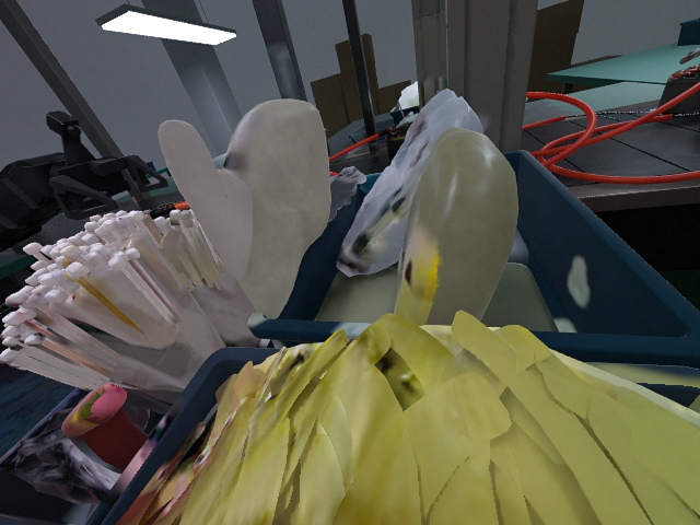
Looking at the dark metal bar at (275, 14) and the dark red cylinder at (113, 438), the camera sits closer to the dark red cylinder.
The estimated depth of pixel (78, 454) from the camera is 16cm.
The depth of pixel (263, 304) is 17cm.
